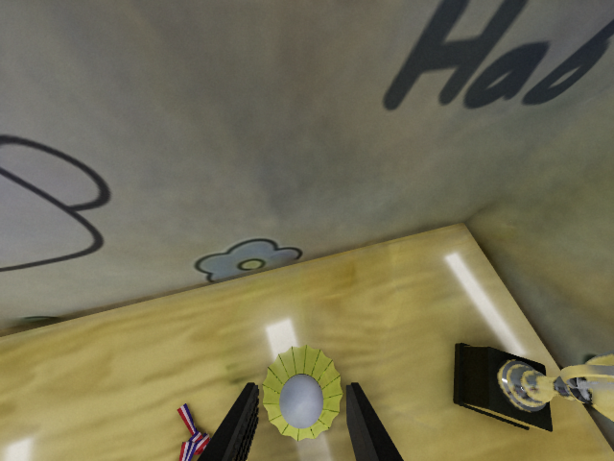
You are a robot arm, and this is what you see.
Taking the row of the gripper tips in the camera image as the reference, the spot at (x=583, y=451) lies below it.
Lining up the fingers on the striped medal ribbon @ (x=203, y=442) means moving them 72 millimeters to the left and 50 millimeters down.
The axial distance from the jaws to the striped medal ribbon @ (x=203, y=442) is 43 millimeters.
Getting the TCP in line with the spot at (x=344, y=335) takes 37 millimeters to the right and 14 millimeters up.
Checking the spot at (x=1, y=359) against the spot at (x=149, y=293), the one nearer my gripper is the spot at (x=149, y=293).
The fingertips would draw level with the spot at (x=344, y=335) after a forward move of 79 millimeters.
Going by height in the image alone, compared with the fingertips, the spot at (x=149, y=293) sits higher.
